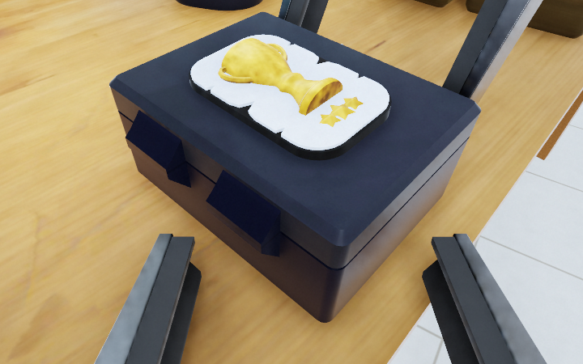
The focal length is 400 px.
(1) What's the depth to the black trophy box at (260, 115)?
Solution: Approx. 5.4 inches
(2) Compute the depth of the spot at pixel (377, 230) in camera coordinates.
Solution: Approx. 5.0 inches
(3) Report the depth value at the spot at pixel (521, 336).
Solution: Approx. 4.1 inches
(4) Please report the distance between the lens and the spot at pixel (345, 113).
Solution: Approx. 5.4 inches
(5) Which would the camera see as farther away: the spot at pixel (380, 196) or the spot at pixel (236, 237)?
Solution: The spot at pixel (236, 237)
(6) Taking depth into account, what's the distance between the black trophy box at (260, 115) and the spot at pixel (345, 113)?
Solution: Approx. 1.1 inches
(7) Roughly how far is the spot at pixel (236, 237) from the spot at pixel (377, 230) in the actual scene?
Solution: Approx. 2.2 inches
(8) Compute the depth of the spot at pixel (443, 114) in camera coordinates.
Solution: Approx. 5.8 inches
